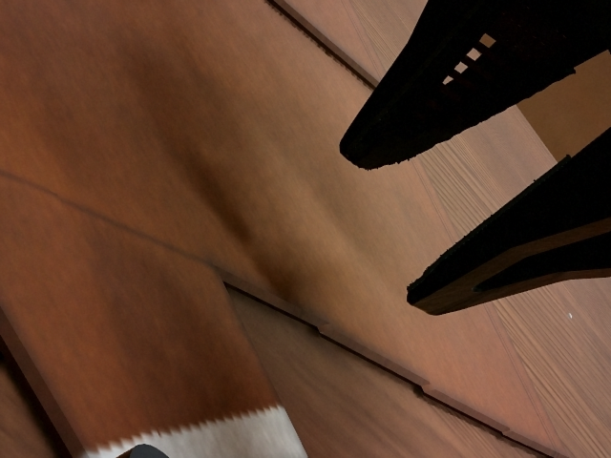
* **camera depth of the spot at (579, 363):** 81.7 centimeters.
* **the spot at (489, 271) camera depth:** 40.0 centimeters.
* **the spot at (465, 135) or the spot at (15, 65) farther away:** The spot at (465, 135).
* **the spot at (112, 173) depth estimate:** 37.1 centimeters.
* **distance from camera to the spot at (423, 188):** 67.3 centimeters.
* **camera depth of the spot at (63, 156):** 35.1 centimeters.
